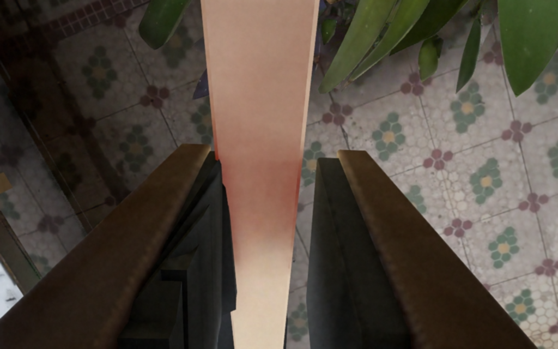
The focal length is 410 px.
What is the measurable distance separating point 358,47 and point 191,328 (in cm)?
41.3

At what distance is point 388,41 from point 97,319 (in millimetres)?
335

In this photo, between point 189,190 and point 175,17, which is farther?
point 175,17

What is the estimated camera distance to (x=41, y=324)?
2.4cm

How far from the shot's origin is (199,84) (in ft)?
1.556

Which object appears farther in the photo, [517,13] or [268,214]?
[517,13]

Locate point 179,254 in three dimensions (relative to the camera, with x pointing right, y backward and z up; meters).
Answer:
(-0.008, -0.034, -0.007)

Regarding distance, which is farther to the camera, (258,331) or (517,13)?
(517,13)

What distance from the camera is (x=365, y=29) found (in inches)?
15.31

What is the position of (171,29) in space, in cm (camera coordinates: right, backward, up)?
(-11.7, -44.5, 15.8)

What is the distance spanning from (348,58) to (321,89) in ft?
0.257

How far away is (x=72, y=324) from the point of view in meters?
0.024

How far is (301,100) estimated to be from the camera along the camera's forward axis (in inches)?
1.86

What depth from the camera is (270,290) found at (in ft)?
0.252

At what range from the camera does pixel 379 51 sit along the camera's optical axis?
335 millimetres

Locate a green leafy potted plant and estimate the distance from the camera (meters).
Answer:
(522, 27), 0.269 meters

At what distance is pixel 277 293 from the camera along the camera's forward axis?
0.078 meters
